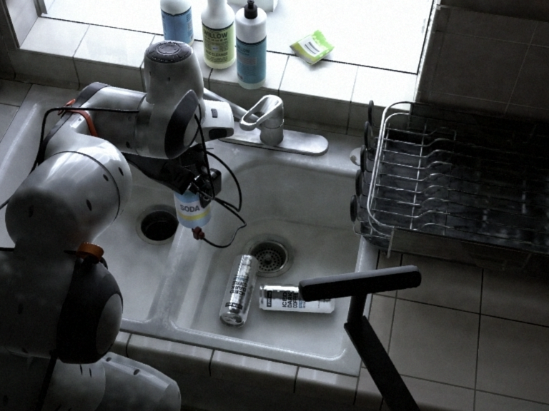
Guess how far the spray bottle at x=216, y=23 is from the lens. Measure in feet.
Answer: 5.3 feet.
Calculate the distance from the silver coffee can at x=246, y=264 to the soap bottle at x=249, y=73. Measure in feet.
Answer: 1.3 feet.
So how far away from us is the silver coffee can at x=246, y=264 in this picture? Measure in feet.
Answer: 5.5 feet.
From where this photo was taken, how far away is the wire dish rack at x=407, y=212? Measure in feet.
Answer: 5.2 feet.
